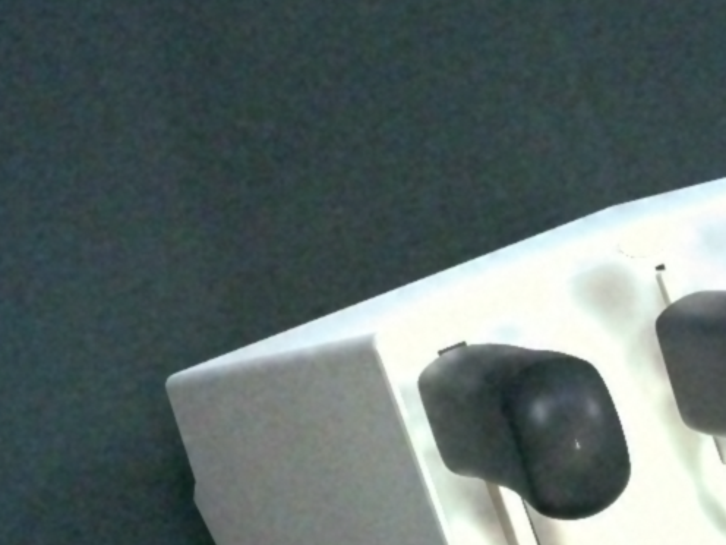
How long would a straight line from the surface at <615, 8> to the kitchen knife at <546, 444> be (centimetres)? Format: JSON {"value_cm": 26.3}
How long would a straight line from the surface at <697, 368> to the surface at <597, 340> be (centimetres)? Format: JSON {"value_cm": 1.5}
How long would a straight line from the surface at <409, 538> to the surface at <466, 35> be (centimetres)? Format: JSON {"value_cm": 18.8}
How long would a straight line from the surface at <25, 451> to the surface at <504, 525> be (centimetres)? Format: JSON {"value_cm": 16.3}
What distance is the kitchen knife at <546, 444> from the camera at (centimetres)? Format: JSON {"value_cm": 39.4}
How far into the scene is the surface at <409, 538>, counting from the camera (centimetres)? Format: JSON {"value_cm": 47.2}
